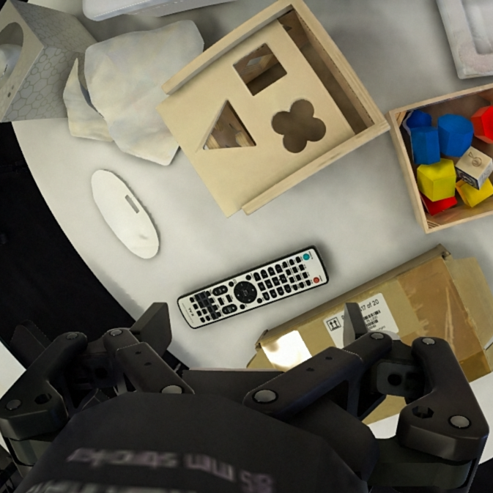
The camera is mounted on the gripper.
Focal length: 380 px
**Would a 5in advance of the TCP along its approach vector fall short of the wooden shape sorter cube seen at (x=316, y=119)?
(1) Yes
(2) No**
(1)

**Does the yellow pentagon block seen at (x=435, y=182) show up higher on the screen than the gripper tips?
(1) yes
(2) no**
(1)

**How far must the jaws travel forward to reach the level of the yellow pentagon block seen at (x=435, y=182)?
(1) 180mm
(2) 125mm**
(1)

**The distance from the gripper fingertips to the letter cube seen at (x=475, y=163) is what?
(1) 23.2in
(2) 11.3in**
(2)

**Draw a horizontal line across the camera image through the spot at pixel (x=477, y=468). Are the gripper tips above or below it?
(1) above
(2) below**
(1)

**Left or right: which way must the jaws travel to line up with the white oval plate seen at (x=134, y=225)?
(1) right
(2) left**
(2)

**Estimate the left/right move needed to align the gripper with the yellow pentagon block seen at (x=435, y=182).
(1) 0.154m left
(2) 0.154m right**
(2)

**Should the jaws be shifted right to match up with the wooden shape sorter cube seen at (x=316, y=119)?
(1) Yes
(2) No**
(1)

